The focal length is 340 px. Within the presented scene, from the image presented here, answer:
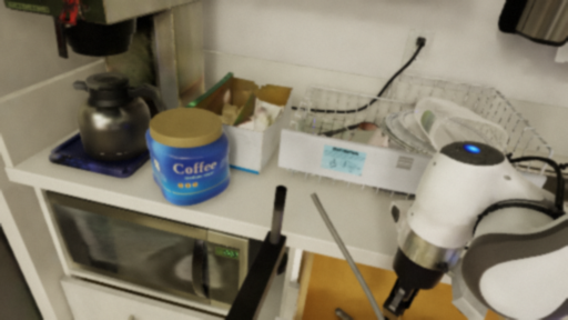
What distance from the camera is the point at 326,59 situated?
112.8 cm

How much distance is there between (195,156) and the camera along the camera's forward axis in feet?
2.181

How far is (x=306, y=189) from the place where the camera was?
816mm

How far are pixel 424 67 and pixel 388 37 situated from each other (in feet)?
0.481

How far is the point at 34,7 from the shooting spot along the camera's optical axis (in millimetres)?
636

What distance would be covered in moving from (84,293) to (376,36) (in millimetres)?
1180

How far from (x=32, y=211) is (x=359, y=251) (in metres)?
0.821

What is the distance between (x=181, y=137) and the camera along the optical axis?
66.1 cm

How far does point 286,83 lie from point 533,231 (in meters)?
0.944

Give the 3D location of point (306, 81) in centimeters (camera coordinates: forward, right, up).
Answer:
(116.8, 7.8, 26.7)

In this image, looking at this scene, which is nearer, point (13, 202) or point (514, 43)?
point (13, 202)

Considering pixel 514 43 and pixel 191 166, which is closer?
pixel 191 166

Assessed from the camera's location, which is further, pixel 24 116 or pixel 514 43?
pixel 514 43

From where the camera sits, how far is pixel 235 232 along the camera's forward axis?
71.8cm

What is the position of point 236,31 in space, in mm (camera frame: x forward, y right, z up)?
(1146, -158, 429)

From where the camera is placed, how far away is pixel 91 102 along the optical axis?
30.26 inches

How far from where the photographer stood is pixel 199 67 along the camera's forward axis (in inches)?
40.69

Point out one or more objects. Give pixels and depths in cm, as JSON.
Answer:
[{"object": "jar", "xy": [169, 169], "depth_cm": 67.7}, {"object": "dish drainer", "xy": [350, 167], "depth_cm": 78.7}]
